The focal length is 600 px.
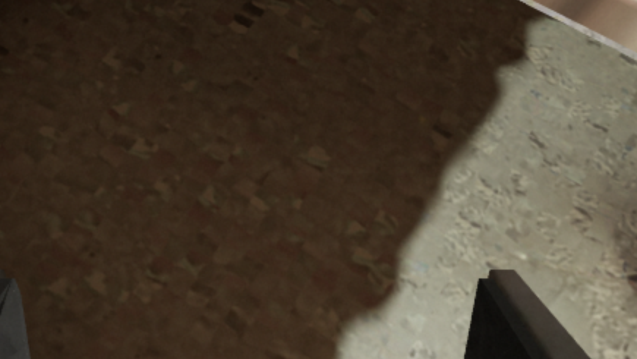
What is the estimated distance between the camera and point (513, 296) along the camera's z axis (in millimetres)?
92

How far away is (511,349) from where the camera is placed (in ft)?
0.279

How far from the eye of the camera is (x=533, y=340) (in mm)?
84

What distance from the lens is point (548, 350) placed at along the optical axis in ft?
0.265

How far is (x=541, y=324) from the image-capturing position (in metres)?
0.086

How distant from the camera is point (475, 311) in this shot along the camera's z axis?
9.9cm

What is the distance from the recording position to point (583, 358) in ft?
0.262

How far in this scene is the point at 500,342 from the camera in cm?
8.9

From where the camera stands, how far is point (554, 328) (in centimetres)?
8.5
